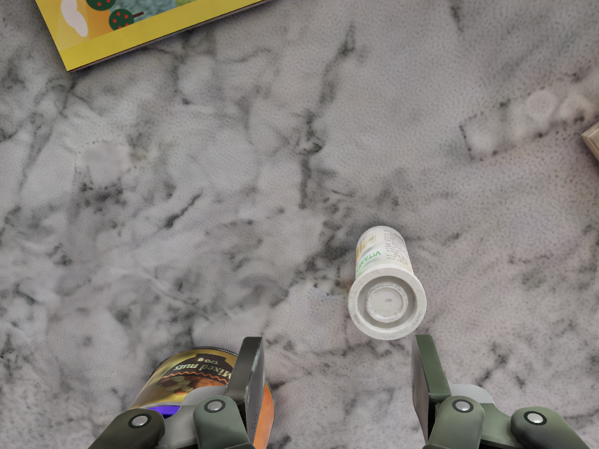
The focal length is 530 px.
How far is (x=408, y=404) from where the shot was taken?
33.6cm

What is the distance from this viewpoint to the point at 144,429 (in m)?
0.14

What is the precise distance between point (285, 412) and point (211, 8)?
24.7cm

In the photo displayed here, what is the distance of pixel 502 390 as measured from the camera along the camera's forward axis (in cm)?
32.6

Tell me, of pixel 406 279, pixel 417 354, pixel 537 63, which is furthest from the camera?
pixel 537 63

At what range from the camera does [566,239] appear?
298 mm

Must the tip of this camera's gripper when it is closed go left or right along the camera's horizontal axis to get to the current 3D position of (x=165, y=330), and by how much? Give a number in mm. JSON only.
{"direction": "left", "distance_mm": 99}

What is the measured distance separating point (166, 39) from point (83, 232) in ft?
0.41

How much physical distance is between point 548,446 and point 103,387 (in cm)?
30.2

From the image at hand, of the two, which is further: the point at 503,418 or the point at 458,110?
the point at 458,110

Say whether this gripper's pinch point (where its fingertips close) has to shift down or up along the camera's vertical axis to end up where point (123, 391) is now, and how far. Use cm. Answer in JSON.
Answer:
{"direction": "down", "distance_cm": 6.2}

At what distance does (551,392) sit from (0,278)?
13.81 inches

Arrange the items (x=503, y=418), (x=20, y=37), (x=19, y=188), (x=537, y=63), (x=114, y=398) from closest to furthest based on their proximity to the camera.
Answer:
1. (x=503, y=418)
2. (x=537, y=63)
3. (x=20, y=37)
4. (x=19, y=188)
5. (x=114, y=398)

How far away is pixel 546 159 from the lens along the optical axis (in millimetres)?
288

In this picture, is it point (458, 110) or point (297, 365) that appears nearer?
point (458, 110)

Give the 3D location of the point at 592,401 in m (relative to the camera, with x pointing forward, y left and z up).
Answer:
(0.321, -0.184, -0.112)

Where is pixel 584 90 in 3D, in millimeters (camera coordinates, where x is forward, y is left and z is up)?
(277, -154, 72)

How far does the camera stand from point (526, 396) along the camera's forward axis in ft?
1.07

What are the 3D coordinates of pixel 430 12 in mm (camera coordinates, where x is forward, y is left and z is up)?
(277, -69, 112)

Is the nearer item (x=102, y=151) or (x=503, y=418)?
(x=503, y=418)

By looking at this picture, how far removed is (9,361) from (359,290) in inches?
10.11

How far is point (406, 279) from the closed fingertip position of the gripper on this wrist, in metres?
0.05

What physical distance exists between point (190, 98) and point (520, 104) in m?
0.18

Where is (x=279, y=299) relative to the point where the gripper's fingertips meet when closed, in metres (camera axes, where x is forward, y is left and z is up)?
(0.132, 0.027, 0.002)

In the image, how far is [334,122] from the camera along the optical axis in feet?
0.97

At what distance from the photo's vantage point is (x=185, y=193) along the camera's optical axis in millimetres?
317

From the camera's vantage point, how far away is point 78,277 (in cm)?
33.9
